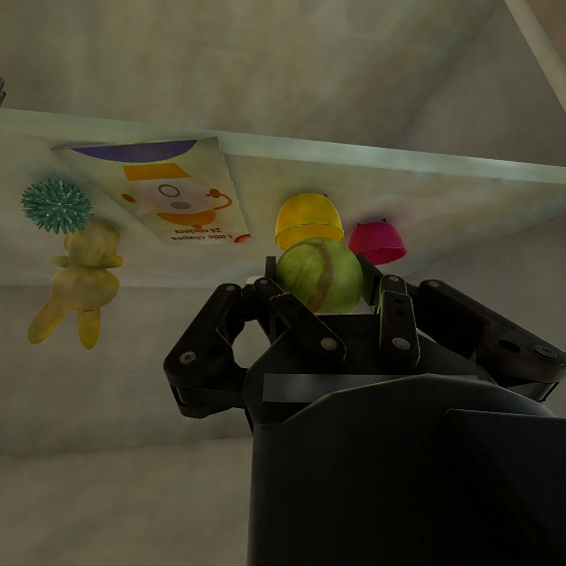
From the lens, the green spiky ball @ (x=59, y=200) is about 5.7 inches away.
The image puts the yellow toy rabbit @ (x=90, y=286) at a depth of 7.5 inches.
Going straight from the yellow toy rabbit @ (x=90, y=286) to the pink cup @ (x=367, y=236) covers 10.4 inches.
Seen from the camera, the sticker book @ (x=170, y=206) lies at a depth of 7.3 inches.
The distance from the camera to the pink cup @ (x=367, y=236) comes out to 8.7 inches.
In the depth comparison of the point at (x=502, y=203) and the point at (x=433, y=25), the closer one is the point at (x=502, y=203).
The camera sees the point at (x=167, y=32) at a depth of 10.6 inches.
